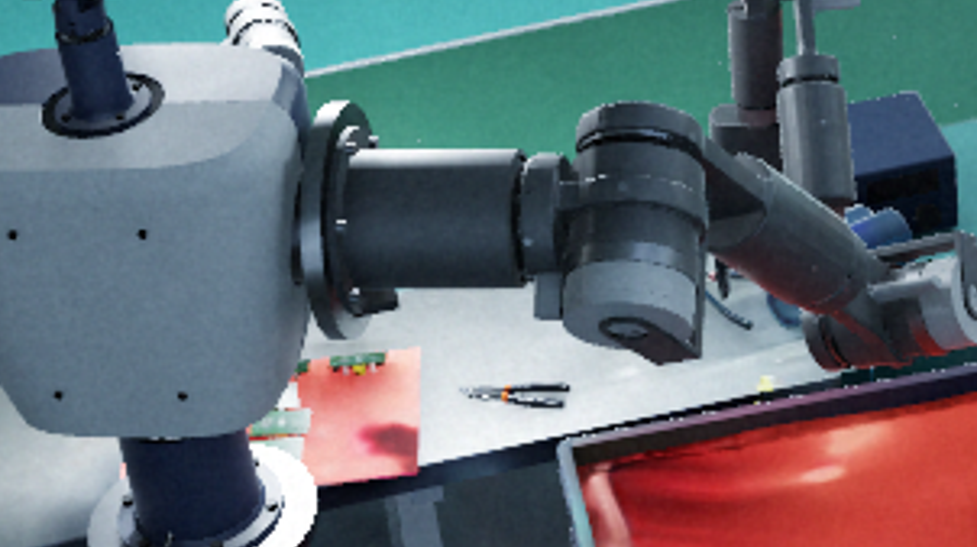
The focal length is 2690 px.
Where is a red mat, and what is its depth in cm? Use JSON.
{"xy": [380, 415], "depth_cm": 256.1}
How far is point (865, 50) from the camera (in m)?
3.039
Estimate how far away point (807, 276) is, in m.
2.083
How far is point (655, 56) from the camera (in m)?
3.083
